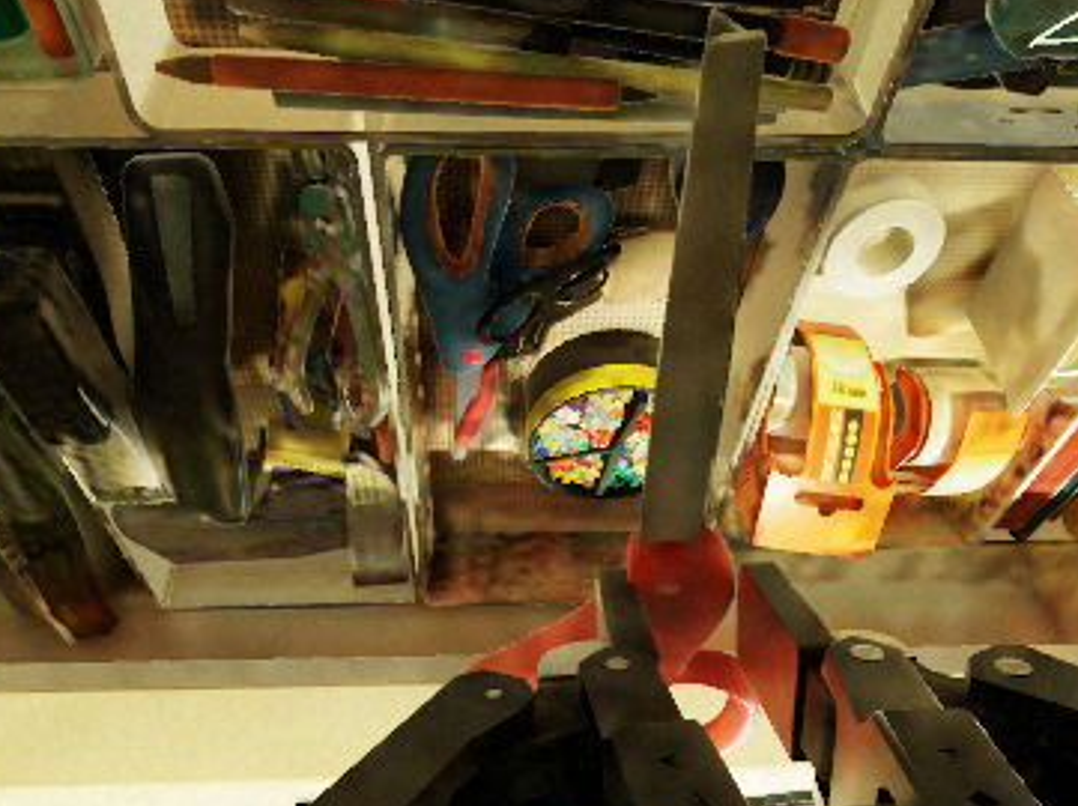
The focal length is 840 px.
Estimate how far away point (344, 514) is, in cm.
43.4
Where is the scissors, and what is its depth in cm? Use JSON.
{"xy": [697, 300], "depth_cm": 10.2}
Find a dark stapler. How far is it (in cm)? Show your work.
Location: (162, 276)
Edge pixels: (134, 343), (232, 337)
Size in pixels = sqrt((232 - 134)**2 + (343 - 337)**2) = 98 px
Physical size ~ 3.9 cm
Distance = focal length * physical size / size in pixels = 840 * 3.9 / 98 = 33.4 cm
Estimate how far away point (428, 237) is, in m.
0.314
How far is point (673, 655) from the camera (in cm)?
18.1
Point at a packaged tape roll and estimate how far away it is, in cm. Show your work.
Location: (819, 392)
Edge pixels: (787, 549), (865, 346)
Size in pixels = sqrt((865 - 787)**2 + (549 - 346)**2) = 217 px
Physical size ~ 9.7 cm
Distance = focal length * physical size / size in pixels = 840 * 9.7 / 217 = 37.5 cm
